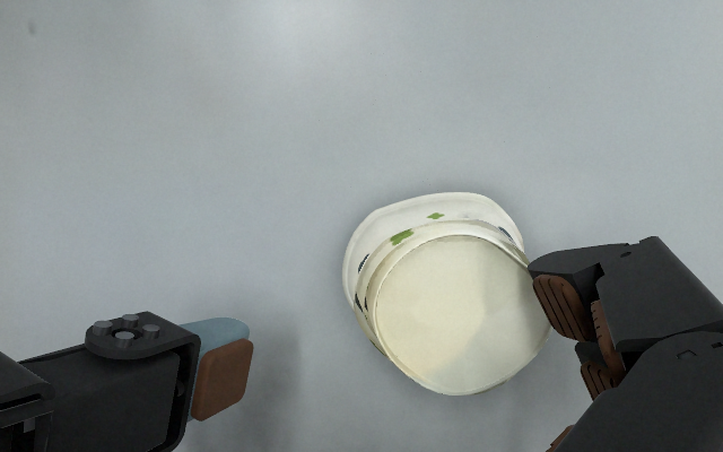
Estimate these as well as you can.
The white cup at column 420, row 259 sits 6.3 in from the camera.
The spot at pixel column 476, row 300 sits 6.4 in from the camera.
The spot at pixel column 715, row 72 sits 6.8 in from the camera.
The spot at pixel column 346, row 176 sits 7.2 in from the camera.
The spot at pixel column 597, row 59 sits 6.7 in from the camera.
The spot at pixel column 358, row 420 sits 8.2 in from the camera.
